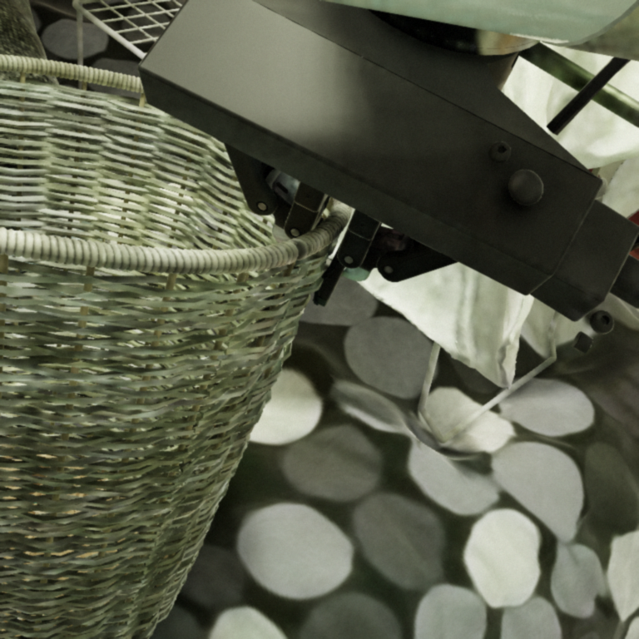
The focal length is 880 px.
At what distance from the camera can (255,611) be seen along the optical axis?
1.942ft

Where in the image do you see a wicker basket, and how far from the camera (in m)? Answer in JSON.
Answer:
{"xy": [190, 485], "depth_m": 0.432}

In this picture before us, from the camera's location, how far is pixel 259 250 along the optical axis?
1.158ft

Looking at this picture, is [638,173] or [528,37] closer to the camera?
[528,37]

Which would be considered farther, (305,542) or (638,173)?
(638,173)

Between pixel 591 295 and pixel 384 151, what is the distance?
69 millimetres

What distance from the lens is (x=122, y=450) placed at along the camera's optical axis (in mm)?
391

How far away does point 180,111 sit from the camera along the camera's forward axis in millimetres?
257

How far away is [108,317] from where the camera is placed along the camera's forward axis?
339 millimetres

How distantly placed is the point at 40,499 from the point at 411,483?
1.263 ft

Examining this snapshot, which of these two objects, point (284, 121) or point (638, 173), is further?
point (638, 173)

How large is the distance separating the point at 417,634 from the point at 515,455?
0.198m

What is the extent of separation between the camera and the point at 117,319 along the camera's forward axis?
0.342 metres

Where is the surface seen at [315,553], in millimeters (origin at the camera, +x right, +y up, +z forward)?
(-3, -172, 648)

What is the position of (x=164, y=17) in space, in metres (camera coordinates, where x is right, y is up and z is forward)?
(-0.221, 0.430, 1.261)

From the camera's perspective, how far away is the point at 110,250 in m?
0.319

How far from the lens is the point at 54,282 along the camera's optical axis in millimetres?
324

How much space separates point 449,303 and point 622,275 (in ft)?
1.367
